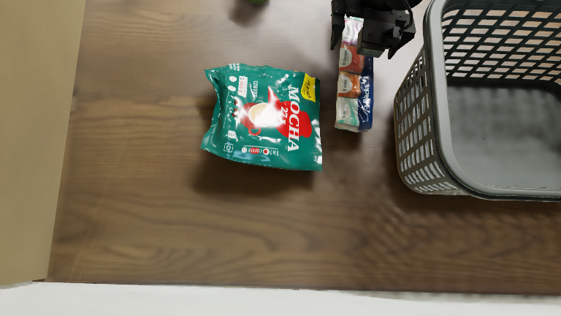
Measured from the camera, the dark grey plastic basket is 777 mm away.
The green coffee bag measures 198 mm across.
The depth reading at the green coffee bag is 684 mm.
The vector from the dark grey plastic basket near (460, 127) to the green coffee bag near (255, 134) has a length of 404 mm.
